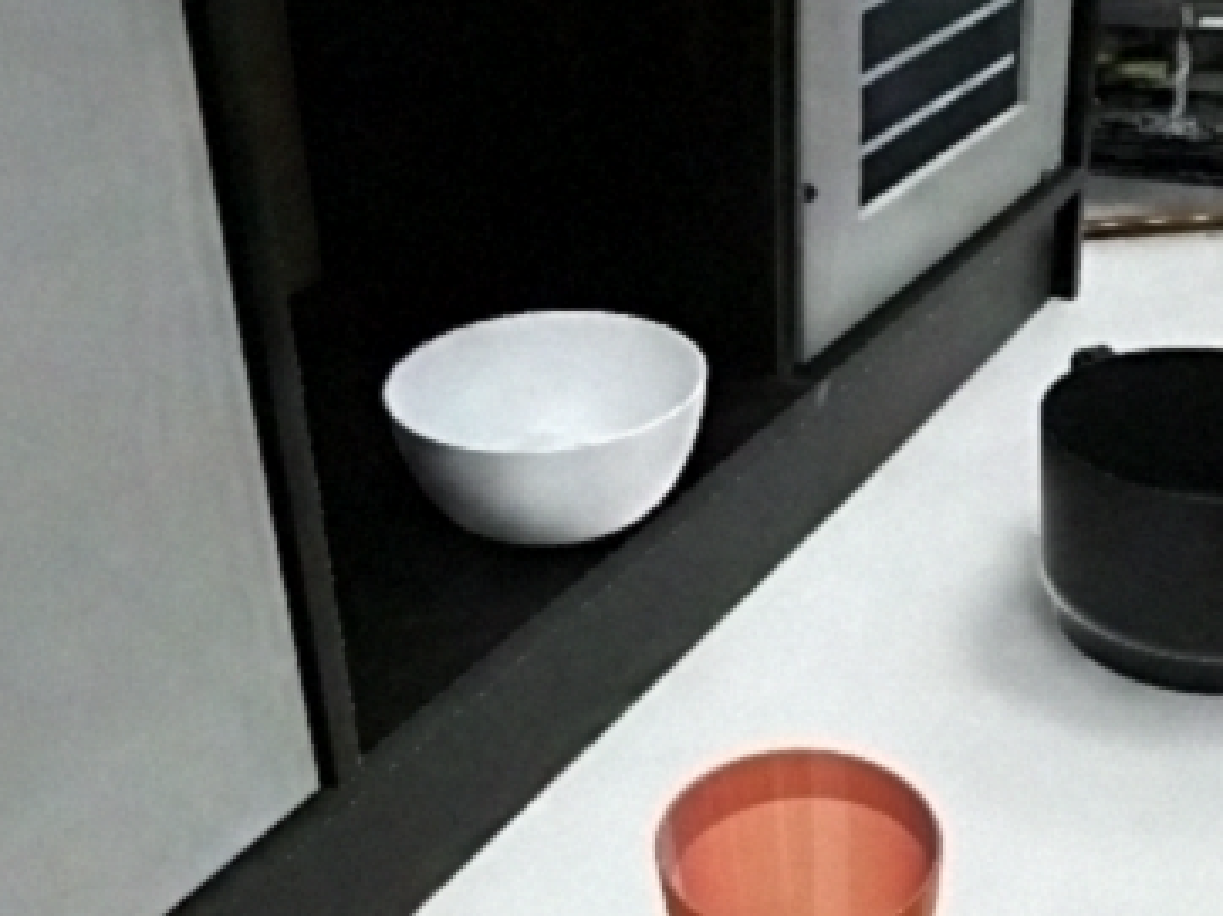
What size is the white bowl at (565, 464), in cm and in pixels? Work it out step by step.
True size ~ 10.7 cm
Edges: (391, 427), (699, 427)
Size in the image = 699 - 391 = 308 px
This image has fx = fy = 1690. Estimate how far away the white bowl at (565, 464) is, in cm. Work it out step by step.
Depth = focal length * true size / size in the image = 1690 * 10.7 / 308 = 58.7 cm
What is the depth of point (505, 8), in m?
0.708
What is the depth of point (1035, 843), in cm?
56.4
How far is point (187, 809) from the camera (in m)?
0.440
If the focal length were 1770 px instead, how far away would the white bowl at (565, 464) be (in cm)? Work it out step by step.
Depth = focal length * true size / size in the image = 1770 * 10.7 / 308 = 61.5 cm
